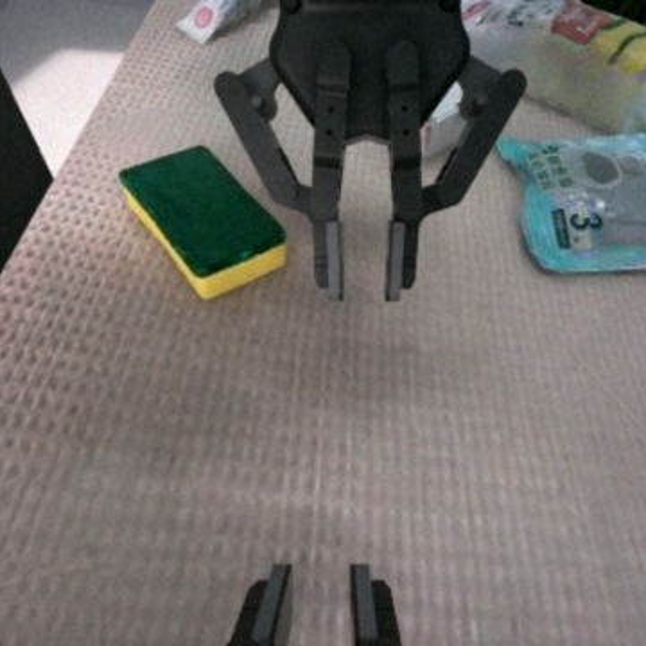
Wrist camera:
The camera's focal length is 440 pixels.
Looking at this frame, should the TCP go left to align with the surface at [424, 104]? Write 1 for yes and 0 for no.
0
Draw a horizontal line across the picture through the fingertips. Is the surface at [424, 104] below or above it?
above
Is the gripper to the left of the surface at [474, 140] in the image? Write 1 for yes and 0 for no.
1
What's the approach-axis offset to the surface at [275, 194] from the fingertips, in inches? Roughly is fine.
2 in
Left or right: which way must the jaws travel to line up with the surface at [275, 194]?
left
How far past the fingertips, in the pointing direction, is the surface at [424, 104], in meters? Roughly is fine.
0.04 m
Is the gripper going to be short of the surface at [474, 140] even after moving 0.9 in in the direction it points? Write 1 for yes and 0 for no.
1
